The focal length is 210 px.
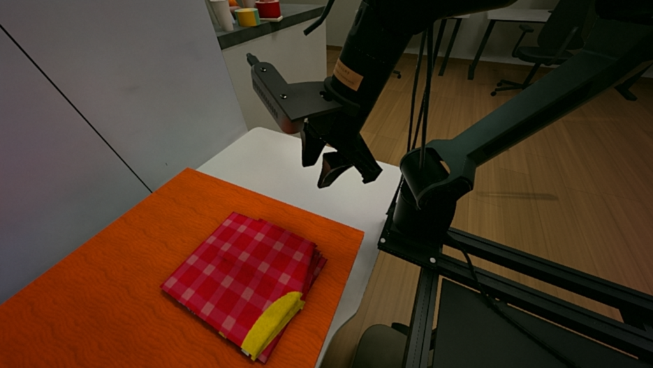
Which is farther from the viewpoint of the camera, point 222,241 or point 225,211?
point 225,211

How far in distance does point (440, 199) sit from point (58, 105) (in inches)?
27.68

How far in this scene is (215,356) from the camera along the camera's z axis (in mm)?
279

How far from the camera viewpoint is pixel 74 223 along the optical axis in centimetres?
47.4

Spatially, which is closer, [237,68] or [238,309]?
[238,309]

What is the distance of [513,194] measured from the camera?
1.551 m

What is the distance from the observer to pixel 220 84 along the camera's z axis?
0.703 metres

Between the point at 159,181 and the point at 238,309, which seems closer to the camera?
the point at 238,309

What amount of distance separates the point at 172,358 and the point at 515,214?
187.1 cm

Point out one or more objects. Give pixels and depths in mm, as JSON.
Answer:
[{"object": "paper cup", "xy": [219, 9], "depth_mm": 697}]

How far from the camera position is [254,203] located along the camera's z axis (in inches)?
18.11

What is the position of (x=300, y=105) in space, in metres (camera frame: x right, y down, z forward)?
(-0.025, -0.075, 0.203)

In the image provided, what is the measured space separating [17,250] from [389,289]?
48.97 inches

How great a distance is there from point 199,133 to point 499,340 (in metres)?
0.870

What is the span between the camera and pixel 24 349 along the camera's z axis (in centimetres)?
29.0

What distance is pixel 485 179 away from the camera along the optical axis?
5.450ft

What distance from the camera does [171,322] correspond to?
1.009 feet

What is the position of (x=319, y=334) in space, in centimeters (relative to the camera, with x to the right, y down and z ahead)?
(-0.9, 20.8, 29.4)
